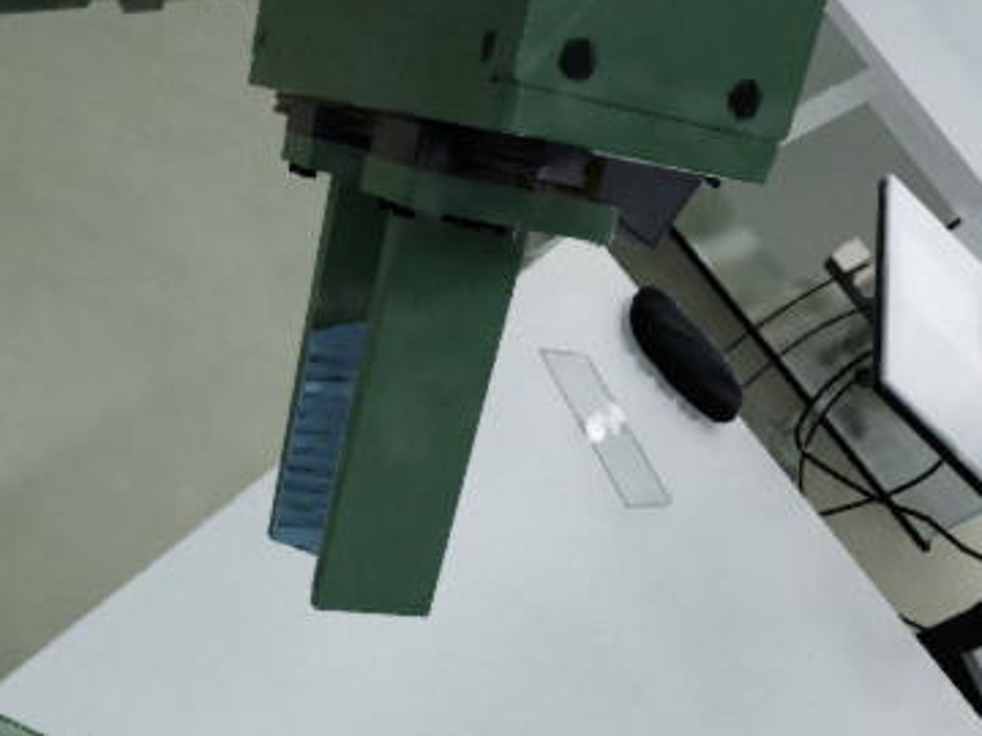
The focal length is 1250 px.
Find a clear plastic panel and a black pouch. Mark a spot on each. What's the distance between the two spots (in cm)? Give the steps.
Clear plastic panel: at (576, 377), depth ≈ 72.7 cm
Black pouch: at (683, 366), depth ≈ 79.2 cm
Difference in the image plane ≈ 8.0 cm
Depth difference = 79.2 − 72.7 = 6.5 cm
Total distance = √(difference in the image plane² + depth difference²) = √(8.0² + 6.5²) = 10.3 cm
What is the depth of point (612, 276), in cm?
84.0
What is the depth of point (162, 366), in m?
1.645
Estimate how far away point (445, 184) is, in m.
0.196
